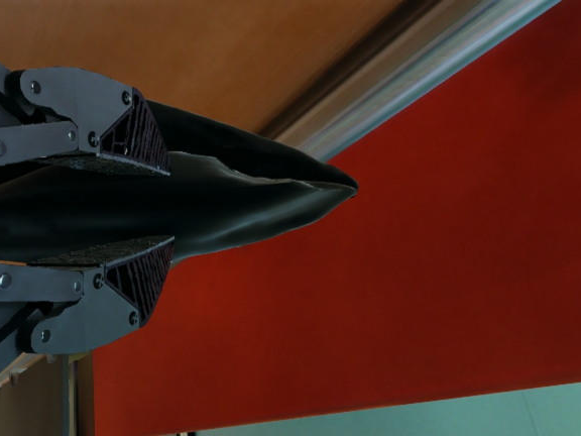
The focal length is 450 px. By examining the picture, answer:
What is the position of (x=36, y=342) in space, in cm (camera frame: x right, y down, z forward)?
(-6.1, 3.0, 10.7)

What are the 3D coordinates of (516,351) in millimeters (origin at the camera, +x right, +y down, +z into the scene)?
(199, 117, 399)

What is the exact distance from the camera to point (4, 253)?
19.6 centimetres

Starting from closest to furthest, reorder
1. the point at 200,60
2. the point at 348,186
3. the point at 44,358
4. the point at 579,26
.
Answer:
1. the point at 348,186
2. the point at 579,26
3. the point at 200,60
4. the point at 44,358

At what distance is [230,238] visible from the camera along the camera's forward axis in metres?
0.25

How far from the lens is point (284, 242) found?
0.65 meters

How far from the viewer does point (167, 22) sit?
1.423 ft

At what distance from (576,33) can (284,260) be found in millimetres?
421

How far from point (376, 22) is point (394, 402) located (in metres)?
0.41

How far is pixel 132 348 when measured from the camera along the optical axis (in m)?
1.02

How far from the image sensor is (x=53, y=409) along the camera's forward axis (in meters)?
1.46

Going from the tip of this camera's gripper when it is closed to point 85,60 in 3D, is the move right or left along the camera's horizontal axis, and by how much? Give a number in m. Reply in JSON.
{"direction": "left", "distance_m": 0.154}

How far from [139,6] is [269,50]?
0.14 m

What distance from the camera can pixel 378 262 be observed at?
1.705 ft

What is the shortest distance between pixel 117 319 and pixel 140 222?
0.185 ft

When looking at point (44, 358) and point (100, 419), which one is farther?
point (44, 358)

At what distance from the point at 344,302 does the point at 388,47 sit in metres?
0.30

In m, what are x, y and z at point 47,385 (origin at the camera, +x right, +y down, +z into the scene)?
(-0.850, 0.584, 1.548)

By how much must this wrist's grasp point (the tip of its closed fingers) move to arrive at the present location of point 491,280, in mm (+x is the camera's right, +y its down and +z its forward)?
(244, 63, 218)

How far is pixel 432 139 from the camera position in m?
0.48

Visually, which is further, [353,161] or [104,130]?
[353,161]

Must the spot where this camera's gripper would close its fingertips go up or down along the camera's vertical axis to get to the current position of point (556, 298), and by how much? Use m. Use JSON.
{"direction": "down", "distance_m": 0.072}

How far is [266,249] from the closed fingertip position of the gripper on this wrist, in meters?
0.48

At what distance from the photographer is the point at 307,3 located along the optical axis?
446mm

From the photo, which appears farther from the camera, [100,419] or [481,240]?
[100,419]

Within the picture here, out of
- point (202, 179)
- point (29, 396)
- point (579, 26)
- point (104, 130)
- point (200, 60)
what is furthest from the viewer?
point (29, 396)

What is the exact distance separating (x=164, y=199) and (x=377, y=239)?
37.9 centimetres
